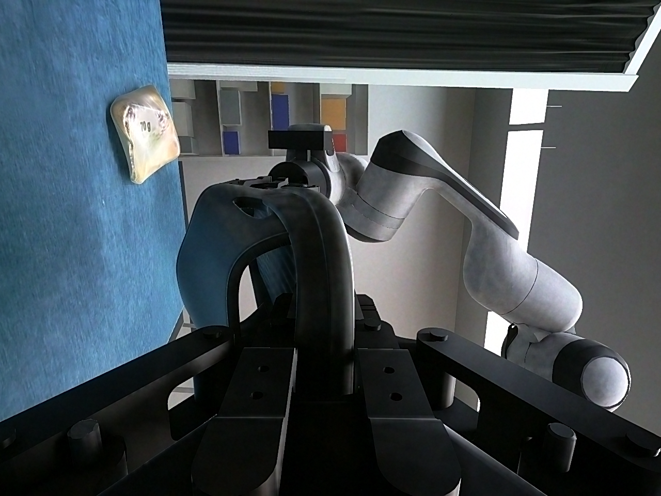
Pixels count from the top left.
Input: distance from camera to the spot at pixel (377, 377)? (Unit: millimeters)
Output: 80 millimeters.
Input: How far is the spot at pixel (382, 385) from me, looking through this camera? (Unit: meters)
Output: 0.077 meters.
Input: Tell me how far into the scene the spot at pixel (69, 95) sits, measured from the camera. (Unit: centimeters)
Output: 33.5 centimeters.
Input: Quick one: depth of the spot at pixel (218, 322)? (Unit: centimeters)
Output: 15.9 centimeters.
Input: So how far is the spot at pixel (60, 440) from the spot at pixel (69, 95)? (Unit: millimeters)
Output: 362 millimeters.
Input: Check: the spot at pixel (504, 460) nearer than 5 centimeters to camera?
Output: No.
